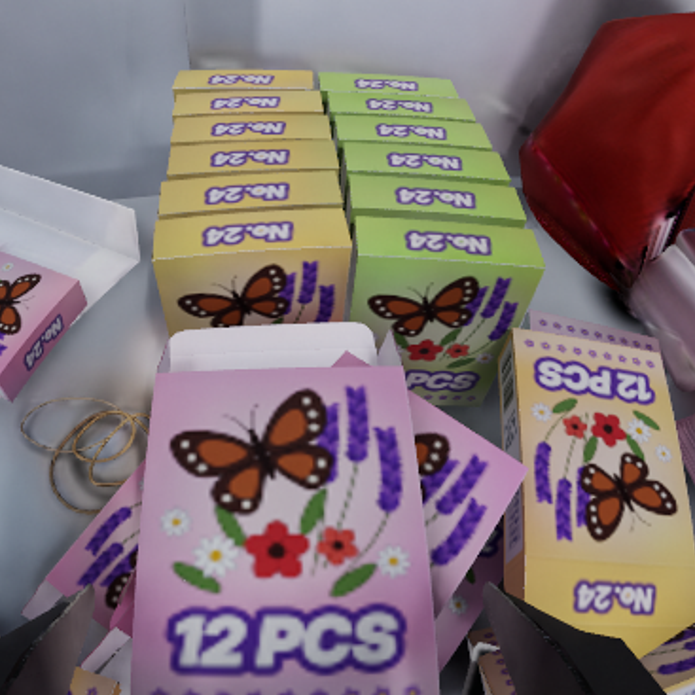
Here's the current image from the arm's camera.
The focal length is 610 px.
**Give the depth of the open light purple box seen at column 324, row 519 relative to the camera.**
Approximately 132 mm.

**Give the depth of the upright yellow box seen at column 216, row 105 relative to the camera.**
Approximately 249 mm.

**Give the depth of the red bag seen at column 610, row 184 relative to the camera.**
Approximately 284 mm.

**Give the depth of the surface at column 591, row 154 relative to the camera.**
Approximately 284 mm.

